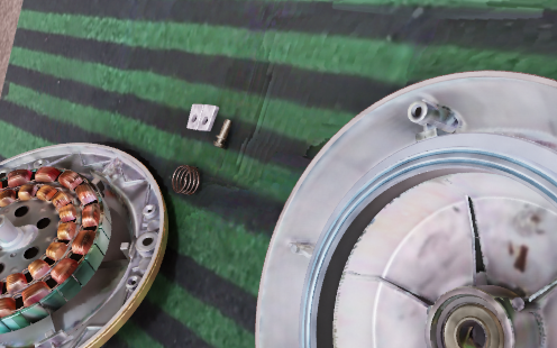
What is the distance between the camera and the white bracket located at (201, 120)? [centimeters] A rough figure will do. 44
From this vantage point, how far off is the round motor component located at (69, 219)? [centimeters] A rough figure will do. 43
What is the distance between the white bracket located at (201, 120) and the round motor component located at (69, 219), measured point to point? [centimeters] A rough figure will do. 11
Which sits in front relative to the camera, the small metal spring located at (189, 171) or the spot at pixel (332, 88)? spot at pixel (332, 88)
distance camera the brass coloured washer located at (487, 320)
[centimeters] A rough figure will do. 25
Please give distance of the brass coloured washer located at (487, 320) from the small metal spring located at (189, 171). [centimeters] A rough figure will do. 23
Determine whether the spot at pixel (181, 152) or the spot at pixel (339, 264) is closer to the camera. spot at pixel (339, 264)
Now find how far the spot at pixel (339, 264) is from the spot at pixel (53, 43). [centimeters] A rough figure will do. 46
